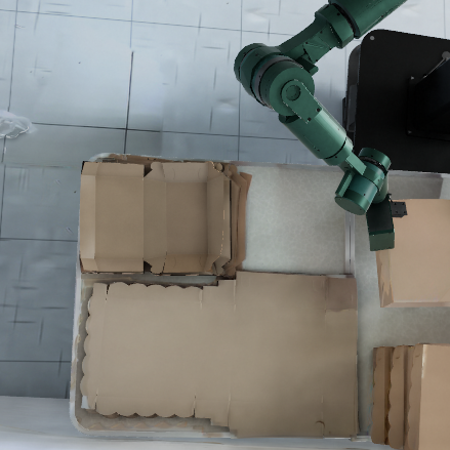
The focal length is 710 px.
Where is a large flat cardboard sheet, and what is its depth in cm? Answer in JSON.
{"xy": [285, 359], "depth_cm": 153.4}
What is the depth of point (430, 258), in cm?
138.6
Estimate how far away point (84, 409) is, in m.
1.485
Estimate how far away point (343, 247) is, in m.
1.612
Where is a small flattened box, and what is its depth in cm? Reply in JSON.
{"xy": [242, 196], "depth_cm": 158.8}
